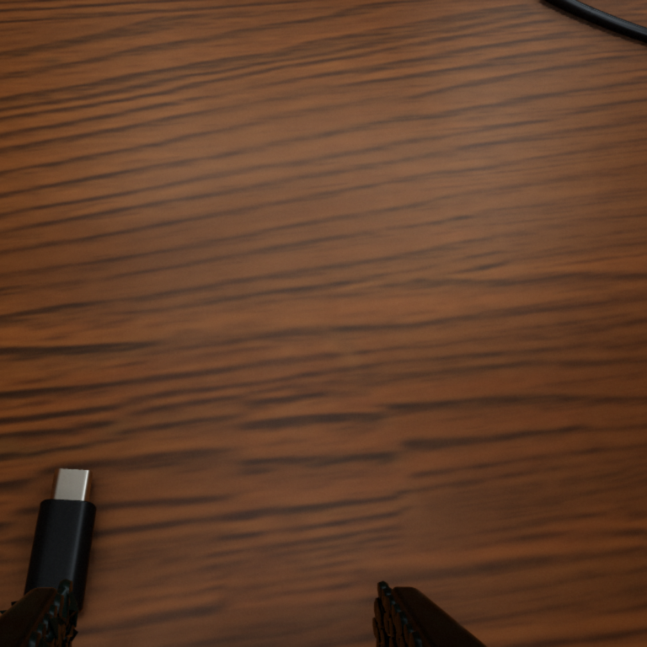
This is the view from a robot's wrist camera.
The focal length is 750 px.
**Is the spot at pixel (247,56) inside 40 cm of the manipulator's finger tips? Return a boolean.**
true

**side-to-side offset of the spot at pixel (440,554) from fingertips
Use cm.**
Compared with the fingertips, the spot at pixel (440,554) sits off to the side by 4.7 cm right.

**Going 4 cm along the direction the fingers point: short of the spot at pixel (342,590) still? Return a boolean.**
true

